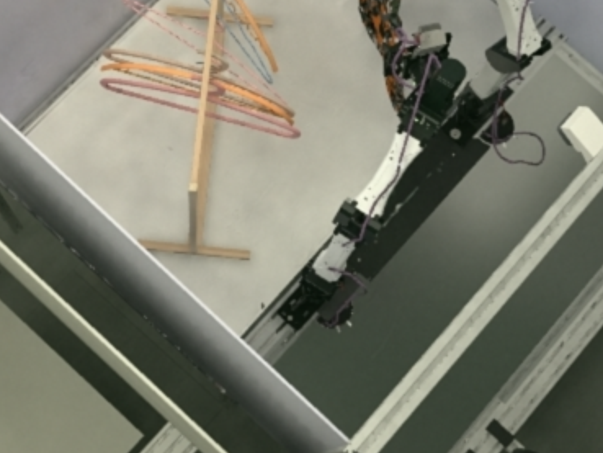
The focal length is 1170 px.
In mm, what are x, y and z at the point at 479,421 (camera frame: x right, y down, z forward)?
(412, 449, 2736)

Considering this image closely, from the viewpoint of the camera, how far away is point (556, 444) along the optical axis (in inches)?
137.84

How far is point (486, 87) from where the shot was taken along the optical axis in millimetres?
2699

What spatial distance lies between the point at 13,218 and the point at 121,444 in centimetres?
96.2

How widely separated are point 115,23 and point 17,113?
32.2 cm

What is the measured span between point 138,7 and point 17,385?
37.27 inches

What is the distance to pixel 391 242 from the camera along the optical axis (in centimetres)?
280.4

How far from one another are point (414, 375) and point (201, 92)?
76.4cm

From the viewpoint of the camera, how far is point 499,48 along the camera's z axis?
2.502 metres

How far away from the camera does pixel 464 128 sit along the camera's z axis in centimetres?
287.5

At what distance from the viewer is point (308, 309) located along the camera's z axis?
9.001ft

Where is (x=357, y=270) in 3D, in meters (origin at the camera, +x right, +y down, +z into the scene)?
(0.132, 0.104, 2.783)

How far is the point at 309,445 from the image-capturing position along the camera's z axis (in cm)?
225.3

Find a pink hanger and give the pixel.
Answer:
(278, 123)

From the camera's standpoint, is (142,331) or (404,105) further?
(142,331)

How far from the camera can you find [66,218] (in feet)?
7.648
